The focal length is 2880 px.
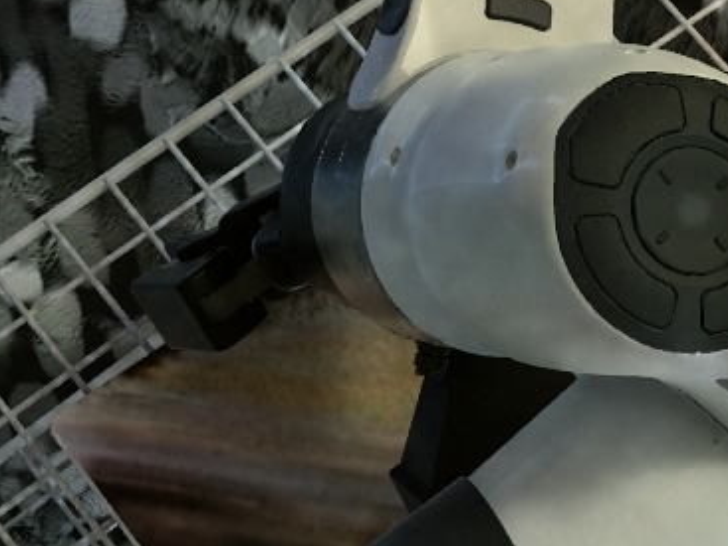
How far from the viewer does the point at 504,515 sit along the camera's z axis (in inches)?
29.64

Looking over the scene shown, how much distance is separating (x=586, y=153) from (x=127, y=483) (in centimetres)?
33.9

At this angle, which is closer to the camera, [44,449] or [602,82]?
[602,82]

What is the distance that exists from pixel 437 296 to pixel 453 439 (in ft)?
0.34

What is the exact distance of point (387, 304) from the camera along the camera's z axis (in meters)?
0.82

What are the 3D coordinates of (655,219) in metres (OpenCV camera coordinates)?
(0.071, -0.013, 0.704)

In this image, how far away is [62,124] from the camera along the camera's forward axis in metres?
1.44

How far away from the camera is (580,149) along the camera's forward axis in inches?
27.76

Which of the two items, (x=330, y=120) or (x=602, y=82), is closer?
(x=602, y=82)

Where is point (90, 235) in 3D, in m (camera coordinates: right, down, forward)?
(-0.133, -0.018, 1.405)

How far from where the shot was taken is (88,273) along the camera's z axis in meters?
1.04

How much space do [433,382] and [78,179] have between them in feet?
1.86

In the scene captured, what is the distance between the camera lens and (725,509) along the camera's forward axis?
74.6 cm

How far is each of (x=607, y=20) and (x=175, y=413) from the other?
241 millimetres

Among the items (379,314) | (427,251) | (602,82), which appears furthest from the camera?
(379,314)

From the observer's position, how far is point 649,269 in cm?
70.2

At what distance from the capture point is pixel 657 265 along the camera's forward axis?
0.70 meters
